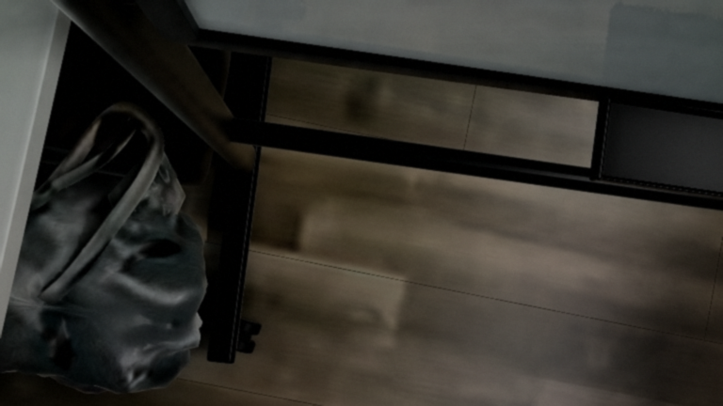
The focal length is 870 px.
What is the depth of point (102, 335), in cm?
91.3
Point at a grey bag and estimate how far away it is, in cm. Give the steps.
Location: (95, 247)
Edges: (88, 393), (150, 115)
Apparent size = sqrt((150 - 88)**2 + (393 - 115)**2) = 285 px
Physical size ~ 31.1 cm
Depth = focal length * physical size / apparent size = 870 * 31.1 / 285 = 94.9 cm
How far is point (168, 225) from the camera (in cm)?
99.6
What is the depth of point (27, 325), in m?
0.904
